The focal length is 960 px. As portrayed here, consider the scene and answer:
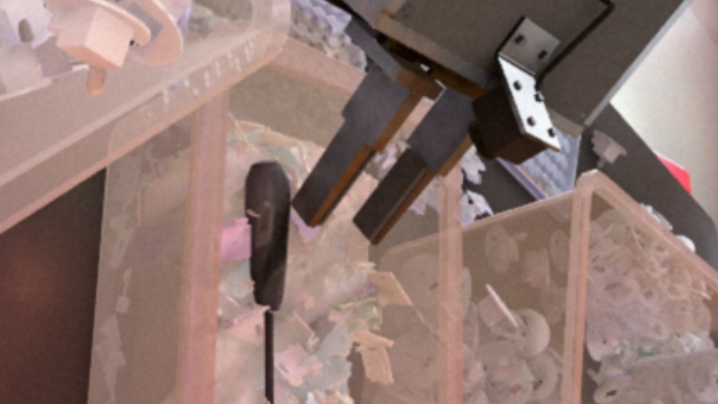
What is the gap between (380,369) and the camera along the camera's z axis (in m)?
0.462

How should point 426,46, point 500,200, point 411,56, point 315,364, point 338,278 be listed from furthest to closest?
point 500,200 → point 338,278 → point 315,364 → point 411,56 → point 426,46

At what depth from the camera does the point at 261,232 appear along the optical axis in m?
0.425

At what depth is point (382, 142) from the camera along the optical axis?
376 mm

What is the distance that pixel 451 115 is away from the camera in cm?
40.9

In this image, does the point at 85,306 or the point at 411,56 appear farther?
the point at 85,306

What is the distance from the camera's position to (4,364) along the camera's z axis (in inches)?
14.67

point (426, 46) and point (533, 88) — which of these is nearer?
point (426, 46)

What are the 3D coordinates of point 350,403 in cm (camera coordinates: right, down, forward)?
(-0.4, 9.6, 45.7)

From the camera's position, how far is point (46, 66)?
1.079 feet

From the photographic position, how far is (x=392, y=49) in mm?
358

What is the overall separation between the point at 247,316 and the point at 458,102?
0.131 metres

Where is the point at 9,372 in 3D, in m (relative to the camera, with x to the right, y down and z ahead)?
(-0.137, 0.067, 0.374)

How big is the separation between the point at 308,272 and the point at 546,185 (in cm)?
31.9

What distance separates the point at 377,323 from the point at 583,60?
0.530ft

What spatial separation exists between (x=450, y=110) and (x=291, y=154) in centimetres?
8.4

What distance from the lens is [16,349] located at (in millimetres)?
377

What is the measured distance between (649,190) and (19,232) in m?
0.665

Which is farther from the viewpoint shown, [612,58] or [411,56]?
[612,58]

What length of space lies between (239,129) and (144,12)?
128 mm

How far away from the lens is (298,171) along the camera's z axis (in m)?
0.450

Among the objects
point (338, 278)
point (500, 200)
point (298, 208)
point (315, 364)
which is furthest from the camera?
point (500, 200)

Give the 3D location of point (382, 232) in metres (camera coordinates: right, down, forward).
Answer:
(0.010, 0.013, 0.422)
